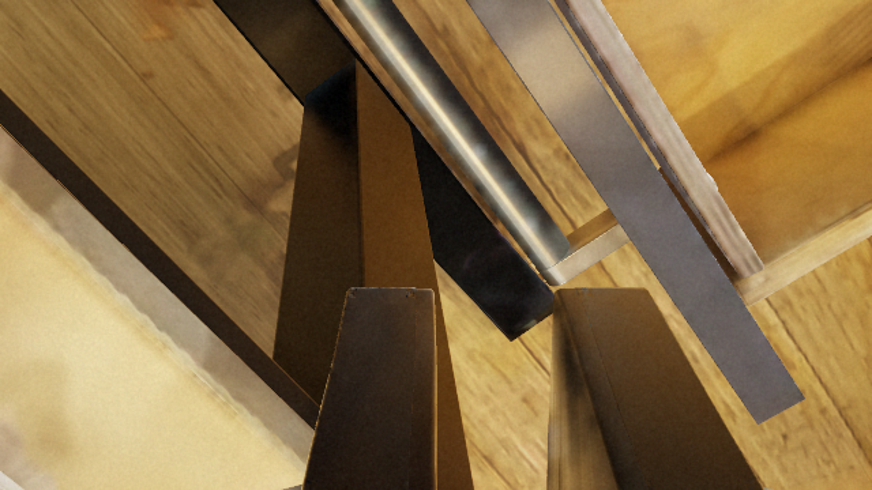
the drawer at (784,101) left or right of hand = right
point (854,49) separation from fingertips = 36 centimeters
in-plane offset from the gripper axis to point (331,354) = left by 5 centimeters / down by 14 centimeters
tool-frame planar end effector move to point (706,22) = right by 10 centimeters / up by 0 centimeters
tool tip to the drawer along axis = 32 centimeters
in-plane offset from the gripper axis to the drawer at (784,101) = right by 14 centimeters / down by 3 centimeters
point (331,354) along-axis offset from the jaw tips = 31 centimeters
